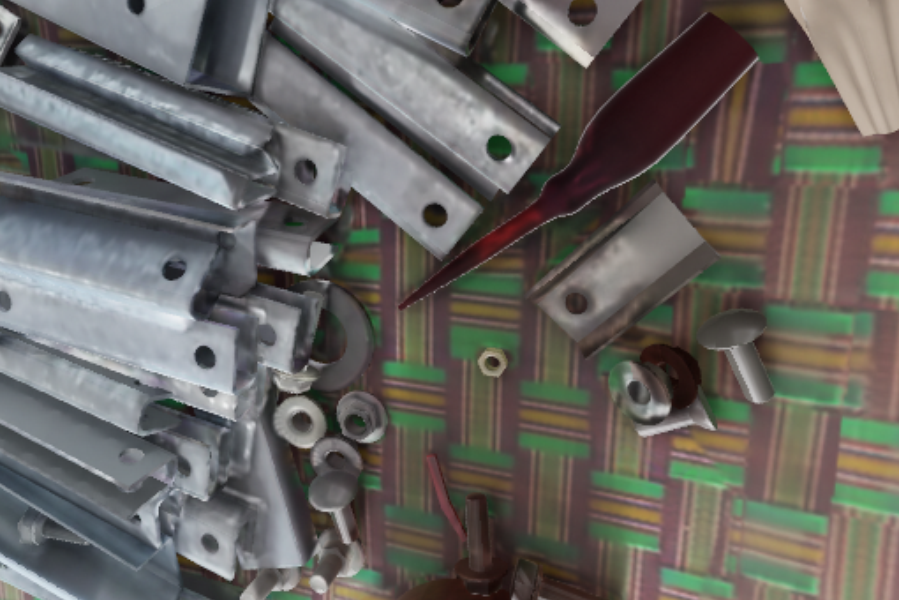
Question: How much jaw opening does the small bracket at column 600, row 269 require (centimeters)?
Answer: 3.7 centimetres

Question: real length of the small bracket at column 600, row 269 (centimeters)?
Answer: 6.6 centimetres

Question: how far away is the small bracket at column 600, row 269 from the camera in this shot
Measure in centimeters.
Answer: 26.9 centimetres

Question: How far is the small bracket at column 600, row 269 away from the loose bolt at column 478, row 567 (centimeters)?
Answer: 14.9 centimetres

